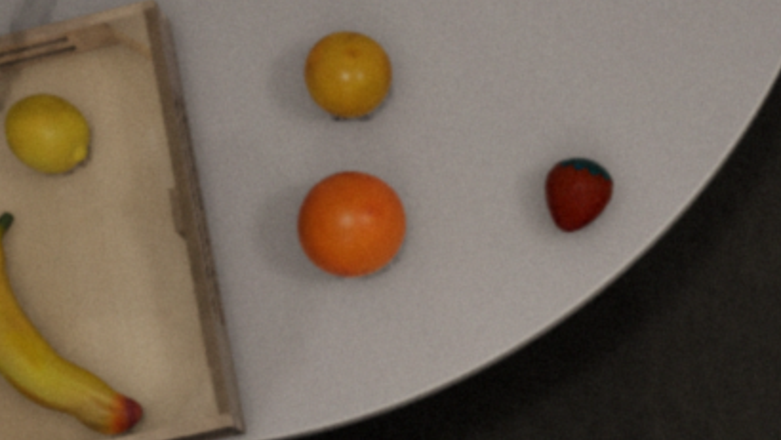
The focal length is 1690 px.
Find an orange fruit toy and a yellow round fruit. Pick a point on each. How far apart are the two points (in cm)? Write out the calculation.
Orange fruit toy: at (368, 239), depth ≈ 110.1 cm
Yellow round fruit: at (340, 67), depth ≈ 114.1 cm
Gap across the image ≈ 11.3 cm
Depth gap = 114.1 - 110.1 = 4.0 cm
Total distance = sqrt(gap across the image^2 + depth gap^2) = sqrt(11.3^2 + 4.0^2) = 12.0 cm
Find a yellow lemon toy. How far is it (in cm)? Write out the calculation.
Position in the image: (54, 138)
Opposite edges: (6, 133), (89, 133)
Apparent size = 89 - 6 = 83 px
Physical size ≈ 5.7 cm
Depth = focal length * physical size / apparent size = 1690 * 5.7 / 83 = 116.1 cm
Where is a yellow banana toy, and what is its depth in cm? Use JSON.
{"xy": [31, 357], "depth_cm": 113.0}
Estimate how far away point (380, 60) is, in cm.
115.2
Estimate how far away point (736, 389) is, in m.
1.819
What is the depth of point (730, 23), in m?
1.172
